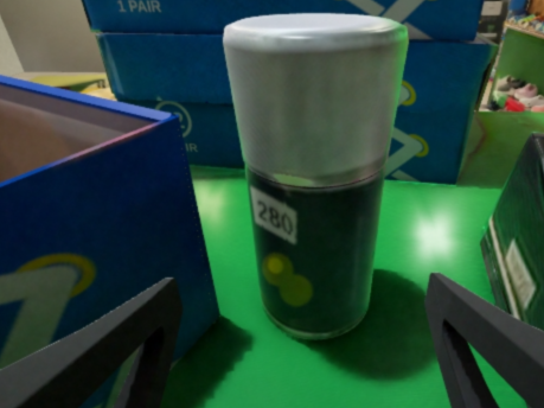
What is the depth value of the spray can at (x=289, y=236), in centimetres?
15.1 centimetres.
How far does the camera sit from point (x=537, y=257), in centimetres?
15.2 centimetres.
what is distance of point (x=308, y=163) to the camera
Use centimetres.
12.8 centimetres.
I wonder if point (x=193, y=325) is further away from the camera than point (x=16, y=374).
Yes.
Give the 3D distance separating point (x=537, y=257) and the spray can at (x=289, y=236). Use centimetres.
11.6 centimetres.
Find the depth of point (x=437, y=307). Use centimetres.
10.0 centimetres.
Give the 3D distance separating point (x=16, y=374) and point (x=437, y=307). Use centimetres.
9.9 centimetres.
